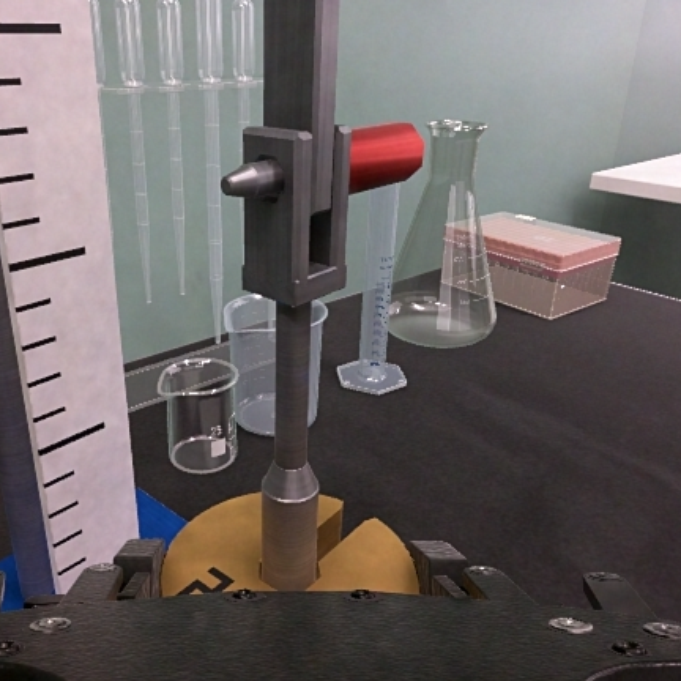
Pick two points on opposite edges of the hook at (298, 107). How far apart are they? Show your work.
True size ≈ 1.1 cm
Endpoints: (263, 107), (335, 107)
Size in pixels = 335 - 263 = 72 px
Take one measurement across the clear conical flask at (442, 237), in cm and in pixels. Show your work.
True size ≈ 14.9 cm
Endpoints: (442, 119), (442, 348)
Size in pixels = 348 - 119 = 229 px
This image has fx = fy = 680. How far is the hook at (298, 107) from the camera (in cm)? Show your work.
Depth = focal length × true size / size in pixels = 680 × 1.1 / 72 = 10.4 cm
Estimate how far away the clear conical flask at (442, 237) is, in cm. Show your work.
Depth = focal length × true size / size in pixels = 680 × 14.9 / 229 = 44.2 cm
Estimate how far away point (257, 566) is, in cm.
13.8
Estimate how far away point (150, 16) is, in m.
0.661
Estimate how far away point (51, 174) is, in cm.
15.7
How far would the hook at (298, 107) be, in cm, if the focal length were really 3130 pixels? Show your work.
Depth = focal length × true size / size in pixels = 3130 × 1.1 / 72 = 47.8 cm
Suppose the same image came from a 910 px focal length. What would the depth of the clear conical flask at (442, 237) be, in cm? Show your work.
Depth = focal length × true size / size in pixels = 910 × 14.9 / 229 = 59.2 cm
